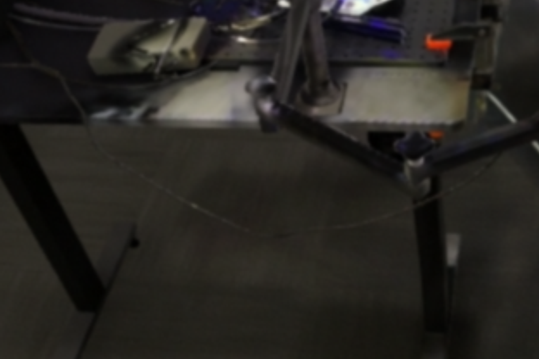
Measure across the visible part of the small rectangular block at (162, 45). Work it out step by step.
True size ≈ 20.1 cm
Endpoints: (90, 50), (209, 42)
Size in pixels = √((209 − 90)² + (50 − 42)²) = 119 px
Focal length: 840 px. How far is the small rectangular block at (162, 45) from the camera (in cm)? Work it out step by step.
Distance = focal length × true size / size in pixels = 840 × 20.1 / 119 = 141.9 cm
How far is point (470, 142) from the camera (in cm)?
86.3
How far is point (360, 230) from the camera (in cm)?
250.7
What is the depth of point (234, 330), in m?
2.314
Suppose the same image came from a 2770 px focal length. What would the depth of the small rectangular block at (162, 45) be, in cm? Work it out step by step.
Distance = focal length × true size / size in pixels = 2770 × 20.1 / 119 = 467.9 cm
